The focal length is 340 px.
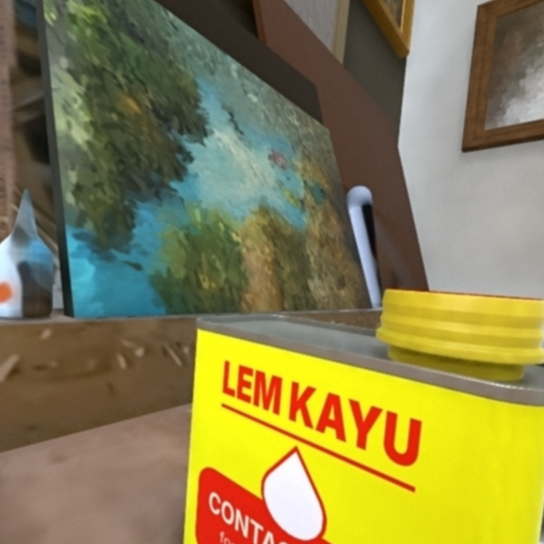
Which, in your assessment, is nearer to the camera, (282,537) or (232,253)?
(282,537)

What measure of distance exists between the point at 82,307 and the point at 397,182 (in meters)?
1.501

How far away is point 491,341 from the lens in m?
0.087

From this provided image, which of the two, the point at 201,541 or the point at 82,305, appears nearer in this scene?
the point at 201,541

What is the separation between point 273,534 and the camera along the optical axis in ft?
0.343

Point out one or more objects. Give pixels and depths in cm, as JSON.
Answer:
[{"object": "yellow glue can", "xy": [382, 473], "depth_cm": 8.6}, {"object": "small nozzle bottle", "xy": [18, 293], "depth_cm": 22.7}, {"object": "landscape canvas painting", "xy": [184, 162], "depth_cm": 41.8}]

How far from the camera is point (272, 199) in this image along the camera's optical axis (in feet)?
1.789

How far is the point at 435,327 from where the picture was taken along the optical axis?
9.1 centimetres

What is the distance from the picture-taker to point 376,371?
8.9cm

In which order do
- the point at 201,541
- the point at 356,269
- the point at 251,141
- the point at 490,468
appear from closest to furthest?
1. the point at 490,468
2. the point at 201,541
3. the point at 251,141
4. the point at 356,269

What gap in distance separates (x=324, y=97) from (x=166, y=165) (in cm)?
86.4

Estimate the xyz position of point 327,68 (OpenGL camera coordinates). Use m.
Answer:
(0.166, 0.645, -1.190)

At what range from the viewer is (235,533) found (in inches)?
4.49

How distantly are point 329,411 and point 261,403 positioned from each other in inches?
0.98

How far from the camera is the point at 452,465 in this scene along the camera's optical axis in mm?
78

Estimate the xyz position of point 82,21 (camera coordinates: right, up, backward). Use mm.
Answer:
(-203, 263, -369)

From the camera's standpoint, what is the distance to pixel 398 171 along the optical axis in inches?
63.06

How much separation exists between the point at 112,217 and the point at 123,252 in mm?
35
